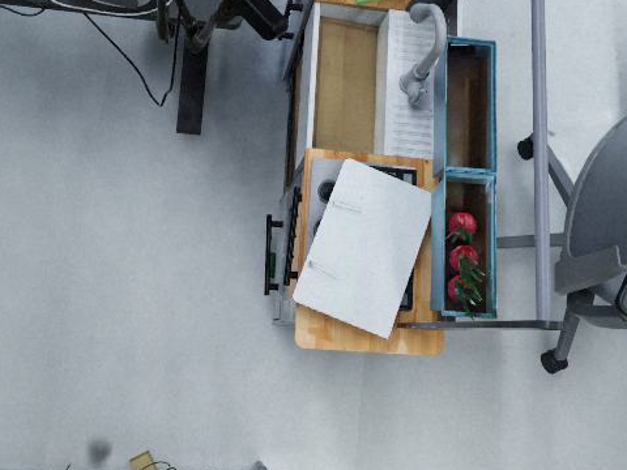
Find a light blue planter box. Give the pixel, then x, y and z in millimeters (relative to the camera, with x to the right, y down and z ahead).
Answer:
(463, 93), at (294, -279, 1339)

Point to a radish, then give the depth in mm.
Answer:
[459,256], 1221 mm

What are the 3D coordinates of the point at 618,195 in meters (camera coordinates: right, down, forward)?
(0.609, -0.081, 1.378)

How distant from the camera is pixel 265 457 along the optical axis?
184.4 cm

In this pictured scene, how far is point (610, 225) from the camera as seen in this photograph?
1.386 metres

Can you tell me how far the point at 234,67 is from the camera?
1974 mm

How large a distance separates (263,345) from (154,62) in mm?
857

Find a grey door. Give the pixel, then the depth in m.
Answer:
(302, 12), 1.585 m

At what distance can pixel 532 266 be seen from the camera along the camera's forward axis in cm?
204.5

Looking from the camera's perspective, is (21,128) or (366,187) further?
(21,128)

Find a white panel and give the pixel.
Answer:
[344,253]

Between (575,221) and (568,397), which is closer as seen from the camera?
(575,221)

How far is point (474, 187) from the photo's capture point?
1.279 metres

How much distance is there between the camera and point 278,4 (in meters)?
2.024

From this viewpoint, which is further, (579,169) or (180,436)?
(579,169)

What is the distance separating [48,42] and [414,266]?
123.3 centimetres

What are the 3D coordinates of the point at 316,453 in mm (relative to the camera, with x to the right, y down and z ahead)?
(8, 580, 1868)

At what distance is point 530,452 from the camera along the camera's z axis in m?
1.968

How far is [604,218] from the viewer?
1.424m

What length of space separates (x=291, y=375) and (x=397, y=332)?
603 millimetres

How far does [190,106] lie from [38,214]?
500 millimetres
